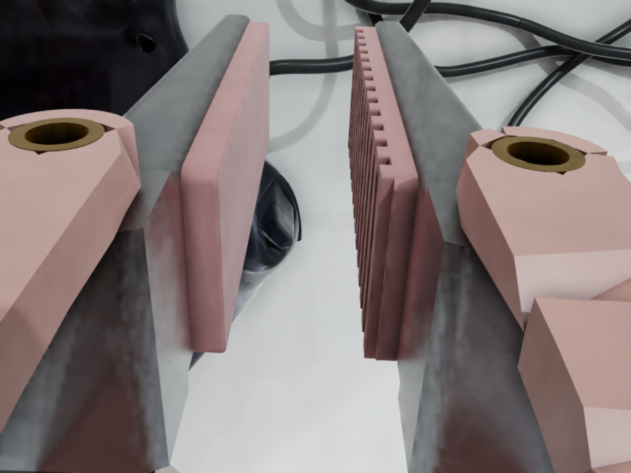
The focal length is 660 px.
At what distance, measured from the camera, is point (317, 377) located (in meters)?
0.244

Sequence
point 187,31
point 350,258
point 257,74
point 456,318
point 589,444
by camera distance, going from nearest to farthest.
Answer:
point 589,444, point 456,318, point 257,74, point 187,31, point 350,258

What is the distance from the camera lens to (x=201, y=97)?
0.067 m

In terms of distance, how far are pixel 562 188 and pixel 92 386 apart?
0.114ft

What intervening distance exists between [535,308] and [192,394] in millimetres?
220

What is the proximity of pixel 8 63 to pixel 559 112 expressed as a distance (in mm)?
175

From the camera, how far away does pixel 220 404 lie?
9.42 inches

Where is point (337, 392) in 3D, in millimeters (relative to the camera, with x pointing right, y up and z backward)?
(8, -58, -248)

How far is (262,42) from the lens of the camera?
3.62 inches

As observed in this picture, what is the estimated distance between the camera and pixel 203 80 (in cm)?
7.2

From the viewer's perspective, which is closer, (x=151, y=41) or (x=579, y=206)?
(x=579, y=206)

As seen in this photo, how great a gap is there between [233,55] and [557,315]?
6.6 centimetres

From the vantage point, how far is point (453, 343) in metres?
0.045

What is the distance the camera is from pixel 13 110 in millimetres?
169

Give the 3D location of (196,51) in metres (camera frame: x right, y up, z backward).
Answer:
(-0.015, 0.023, -0.082)

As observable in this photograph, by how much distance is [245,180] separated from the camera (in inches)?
2.97

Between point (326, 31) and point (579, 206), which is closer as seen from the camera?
point (579, 206)
